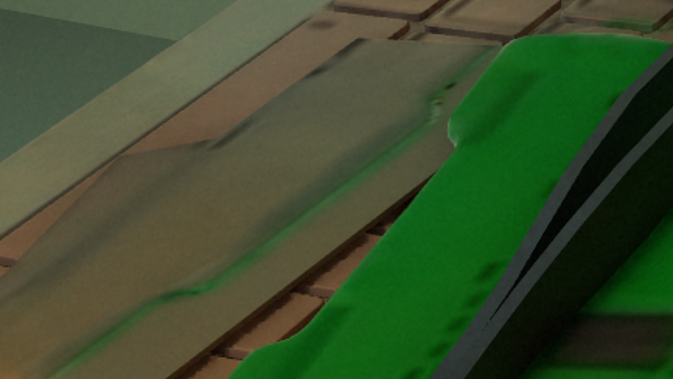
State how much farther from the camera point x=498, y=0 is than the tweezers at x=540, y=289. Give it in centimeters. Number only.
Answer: 10.9
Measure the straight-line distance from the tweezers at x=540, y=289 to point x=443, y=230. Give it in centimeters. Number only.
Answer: 3.2
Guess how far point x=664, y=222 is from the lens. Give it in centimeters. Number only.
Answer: 40.7
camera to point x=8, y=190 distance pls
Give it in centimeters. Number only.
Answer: 45.6
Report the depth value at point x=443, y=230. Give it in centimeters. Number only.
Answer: 41.1
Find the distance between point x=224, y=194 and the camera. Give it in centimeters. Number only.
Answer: 43.6
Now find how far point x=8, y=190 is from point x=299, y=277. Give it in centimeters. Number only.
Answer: 5.8
